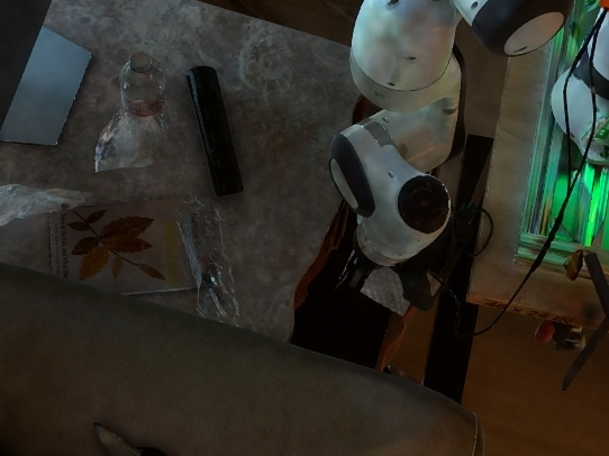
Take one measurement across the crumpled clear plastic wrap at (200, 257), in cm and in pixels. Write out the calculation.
Actual size ≈ 6.4 cm
Edge pixels: (183, 260), (225, 253)
Size in pixels = sqrt((225 - 183)^2 + (260 - 253)^2) = 43 px
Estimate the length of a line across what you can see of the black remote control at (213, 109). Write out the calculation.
Actual size ≈ 4.7 cm
Edge pixels: (195, 114), (225, 107)
Size in pixels = sqrt((225 - 195)^2 + (114 - 107)^2) = 31 px
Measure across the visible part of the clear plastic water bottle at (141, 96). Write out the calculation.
Actual size ≈ 6.3 cm
Edge pixels: (121, 98), (166, 94)
Size in pixels = sqrt((166 - 121)^2 + (98 - 94)^2) = 45 px
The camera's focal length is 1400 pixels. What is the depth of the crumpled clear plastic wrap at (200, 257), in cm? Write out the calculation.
Depth = focal length * actual size / size in pixels = 1400 * 6.4 / 43 = 208.4 cm
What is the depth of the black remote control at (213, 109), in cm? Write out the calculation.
Depth = focal length * actual size / size in pixels = 1400 * 4.7 / 31 = 212.3 cm
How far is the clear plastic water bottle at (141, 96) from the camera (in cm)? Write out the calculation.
Depth = focal length * actual size / size in pixels = 1400 * 6.3 / 45 = 196.0 cm
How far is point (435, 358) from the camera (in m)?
2.510
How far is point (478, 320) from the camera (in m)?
2.661
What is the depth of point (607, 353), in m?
2.667
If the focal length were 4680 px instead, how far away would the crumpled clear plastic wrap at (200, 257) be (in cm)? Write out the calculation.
Depth = focal length * actual size / size in pixels = 4680 * 6.4 / 43 = 696.6 cm
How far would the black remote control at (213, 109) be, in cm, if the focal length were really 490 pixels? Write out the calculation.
Depth = focal length * actual size / size in pixels = 490 * 4.7 / 31 = 74.3 cm
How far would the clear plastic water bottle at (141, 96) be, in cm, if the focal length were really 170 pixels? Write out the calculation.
Depth = focal length * actual size / size in pixels = 170 * 6.3 / 45 = 23.8 cm
